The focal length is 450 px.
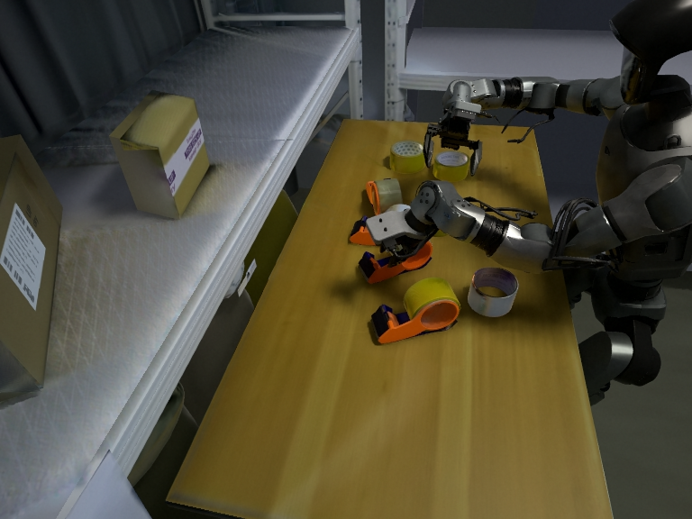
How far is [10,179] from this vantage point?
55.5cm

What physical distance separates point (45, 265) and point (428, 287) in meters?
0.572

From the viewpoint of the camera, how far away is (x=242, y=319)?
109.8cm

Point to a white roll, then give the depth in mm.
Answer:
[495, 310], 831 mm

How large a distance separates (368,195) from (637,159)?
61.5 cm

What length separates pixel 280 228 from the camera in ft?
4.366

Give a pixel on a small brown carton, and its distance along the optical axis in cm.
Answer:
(165,132), 63.3 cm

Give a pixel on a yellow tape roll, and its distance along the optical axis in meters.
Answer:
[450,168], 1.157 meters

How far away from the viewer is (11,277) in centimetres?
47.9

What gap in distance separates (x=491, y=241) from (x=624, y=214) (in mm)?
182

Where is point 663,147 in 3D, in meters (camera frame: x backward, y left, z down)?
(-0.645, -0.457, -0.161)

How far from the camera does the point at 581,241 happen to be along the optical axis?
664 mm

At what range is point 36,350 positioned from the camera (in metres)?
0.486

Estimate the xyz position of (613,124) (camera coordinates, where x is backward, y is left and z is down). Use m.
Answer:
(-0.757, -0.451, -0.228)

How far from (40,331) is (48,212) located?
0.226 m

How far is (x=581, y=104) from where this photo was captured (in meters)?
0.872

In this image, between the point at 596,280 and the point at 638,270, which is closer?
the point at 638,270

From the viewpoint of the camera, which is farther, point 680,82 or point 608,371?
point 608,371

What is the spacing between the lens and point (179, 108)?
685 mm
